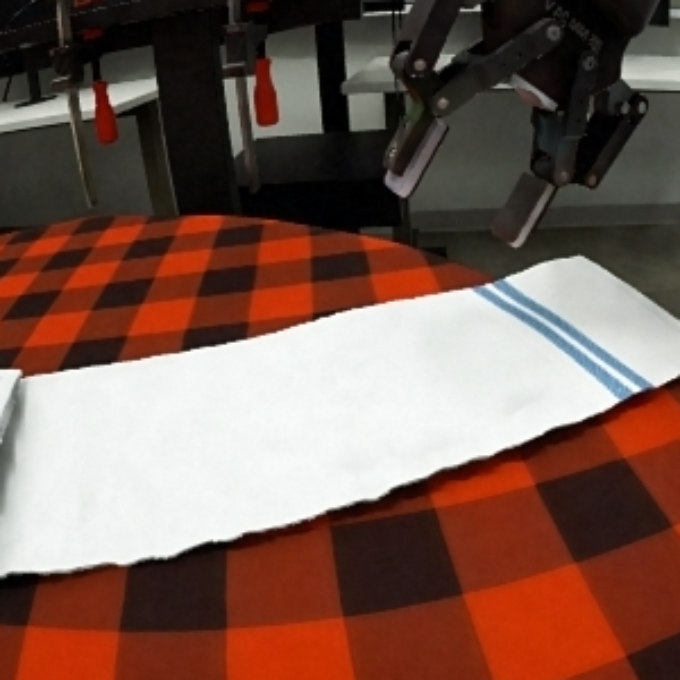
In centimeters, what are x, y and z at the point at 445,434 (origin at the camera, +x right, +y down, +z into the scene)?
(4.4, 4.1, 23.7)

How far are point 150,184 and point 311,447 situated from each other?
6.336ft

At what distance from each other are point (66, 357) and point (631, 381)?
1.049ft

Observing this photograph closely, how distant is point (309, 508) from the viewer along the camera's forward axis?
21.1 cm

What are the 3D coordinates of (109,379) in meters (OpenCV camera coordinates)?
(-0.127, 0.026, 0.295)

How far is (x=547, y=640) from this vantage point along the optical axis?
6.06 inches

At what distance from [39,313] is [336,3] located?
1.376ft

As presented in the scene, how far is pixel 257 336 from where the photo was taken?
12.98 inches

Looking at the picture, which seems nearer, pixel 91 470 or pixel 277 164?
pixel 91 470

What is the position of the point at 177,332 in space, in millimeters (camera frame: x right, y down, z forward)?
(-101, -2, 343)

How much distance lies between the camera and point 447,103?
8.51 inches

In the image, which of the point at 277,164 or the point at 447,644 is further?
the point at 277,164

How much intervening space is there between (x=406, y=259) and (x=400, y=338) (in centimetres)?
10.8

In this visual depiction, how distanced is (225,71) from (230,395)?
1.084 feet

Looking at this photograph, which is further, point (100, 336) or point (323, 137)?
point (323, 137)

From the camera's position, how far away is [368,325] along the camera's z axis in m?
0.31

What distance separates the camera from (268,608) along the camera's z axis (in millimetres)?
182

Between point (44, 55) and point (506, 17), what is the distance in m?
0.63

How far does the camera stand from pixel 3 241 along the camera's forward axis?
1.719ft

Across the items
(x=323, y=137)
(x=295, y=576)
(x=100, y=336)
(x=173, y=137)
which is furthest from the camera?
(x=323, y=137)

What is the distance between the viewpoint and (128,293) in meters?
0.40

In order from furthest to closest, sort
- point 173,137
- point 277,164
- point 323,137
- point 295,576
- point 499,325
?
point 323,137, point 277,164, point 173,137, point 499,325, point 295,576

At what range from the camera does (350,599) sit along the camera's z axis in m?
0.18
